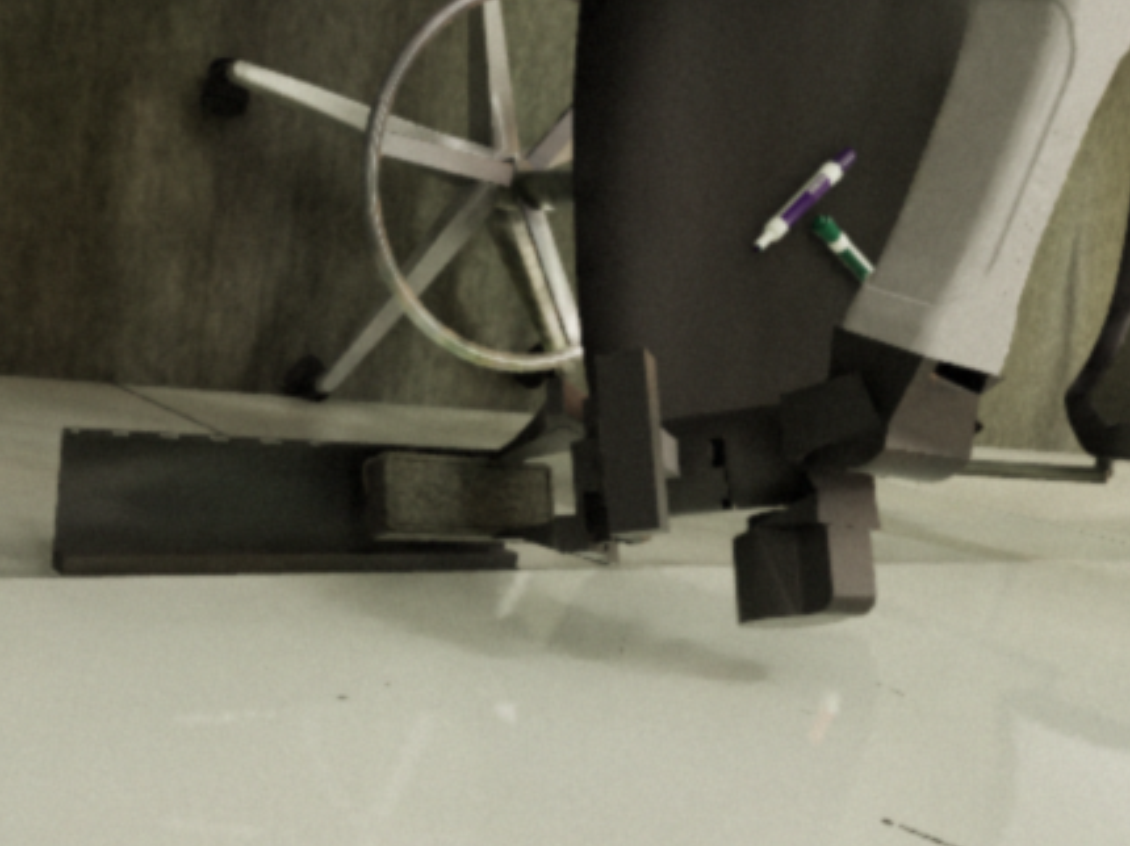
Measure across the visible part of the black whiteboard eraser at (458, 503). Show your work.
True size ≈ 5.1 cm
Edges: (458, 457), (458, 541)
Size in pixels = 541 - 457 = 84 px
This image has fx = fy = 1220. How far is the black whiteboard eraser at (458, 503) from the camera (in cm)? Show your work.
Depth = focal length · true size / size in pixels = 1220 · 5.1 / 84 = 74.1 cm
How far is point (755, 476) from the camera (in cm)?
64.5
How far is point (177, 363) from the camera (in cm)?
160.5
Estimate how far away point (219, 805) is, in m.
0.417
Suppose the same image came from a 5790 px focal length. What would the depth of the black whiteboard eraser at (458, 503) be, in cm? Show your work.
Depth = focal length · true size / size in pixels = 5790 · 5.1 / 84 = 351.5 cm
